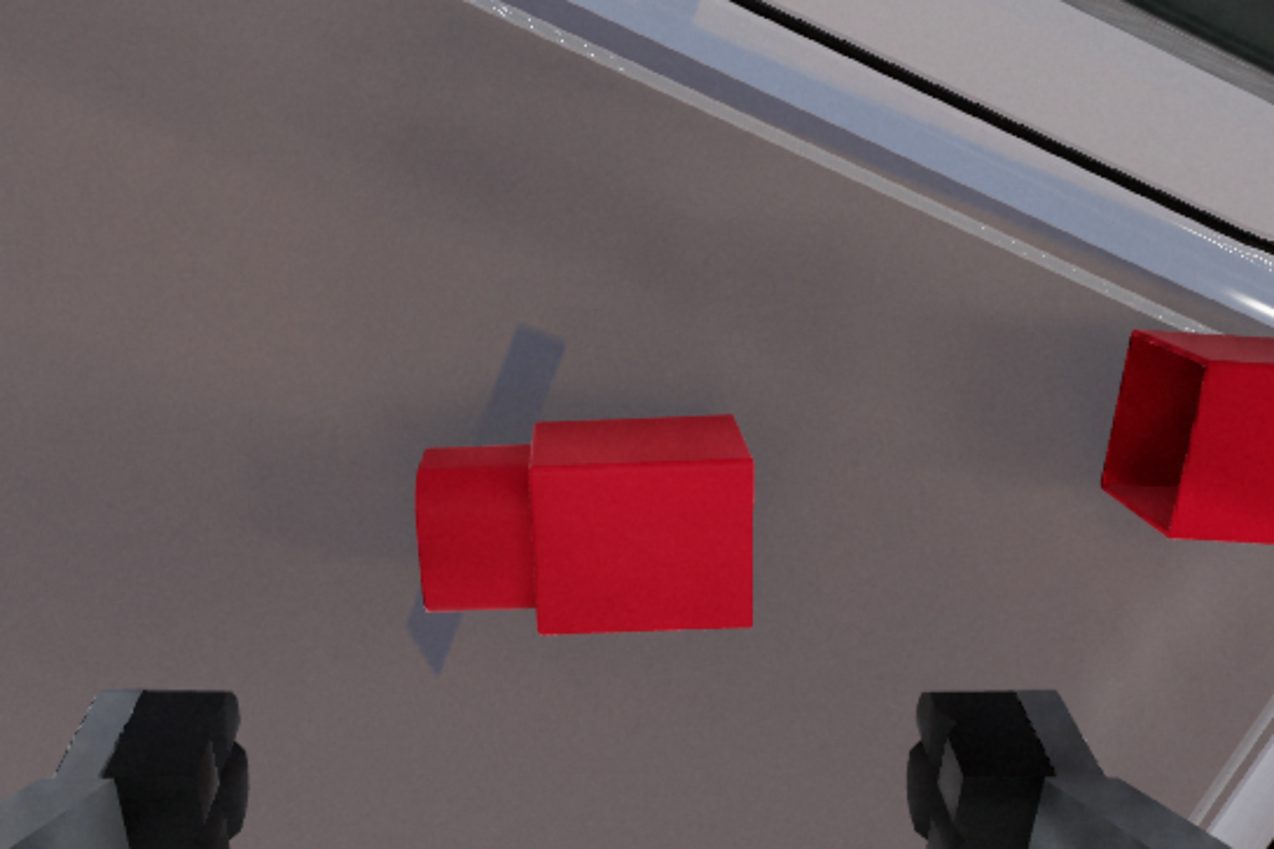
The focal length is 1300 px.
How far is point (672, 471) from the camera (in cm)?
21.9
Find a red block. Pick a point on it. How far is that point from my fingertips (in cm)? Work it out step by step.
Where the fingertips would meet: at (577, 729), depth ≈ 15.3 cm
Red block: at (503, 532), depth ≈ 22.5 cm
Forward = object depth − fingertip depth = 22.5 − 15.3 = 7.2 cm
Right of the fingertips ≈ -1.2 cm
Down from the fingertips ≈ -2.3 cm
Straight-line distance = √(forward² + right² + down²) = √(7.2² + (-1.2)² + (-2.3)²) = 7.7 cm
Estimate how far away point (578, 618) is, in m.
0.228
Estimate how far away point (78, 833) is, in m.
0.129
